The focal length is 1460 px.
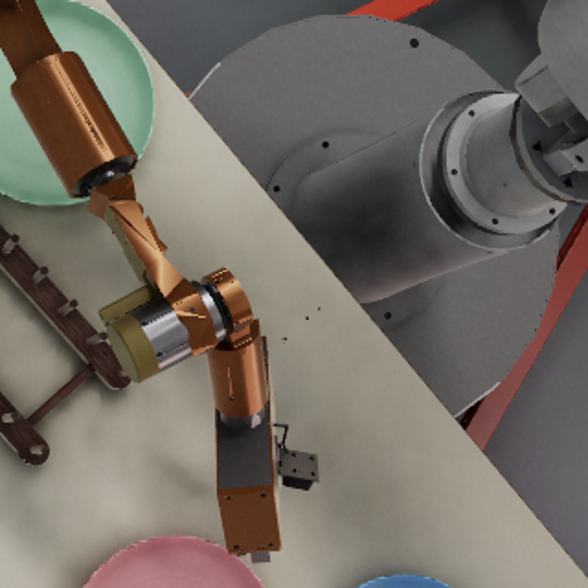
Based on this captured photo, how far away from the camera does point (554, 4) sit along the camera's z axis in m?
1.043

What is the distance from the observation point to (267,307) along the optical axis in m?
1.372

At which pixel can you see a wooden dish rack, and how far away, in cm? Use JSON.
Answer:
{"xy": [76, 329], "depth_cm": 129.7}

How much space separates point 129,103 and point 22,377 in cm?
27.1

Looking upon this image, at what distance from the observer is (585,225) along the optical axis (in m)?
2.180

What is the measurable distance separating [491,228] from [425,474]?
24.2 cm

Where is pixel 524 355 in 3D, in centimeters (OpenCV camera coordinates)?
(33.1, 8.8, 212.9)

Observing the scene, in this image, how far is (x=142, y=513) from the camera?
131.8cm

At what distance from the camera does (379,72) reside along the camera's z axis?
1.870 m

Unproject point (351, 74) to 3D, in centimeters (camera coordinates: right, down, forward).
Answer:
(7.4, -27.9, 185.9)

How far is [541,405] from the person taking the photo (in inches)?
89.22

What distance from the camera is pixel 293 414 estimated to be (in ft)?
4.490

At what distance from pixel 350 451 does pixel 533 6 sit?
1177 mm

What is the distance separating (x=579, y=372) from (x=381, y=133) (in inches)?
24.85

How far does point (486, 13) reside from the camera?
231.0 cm
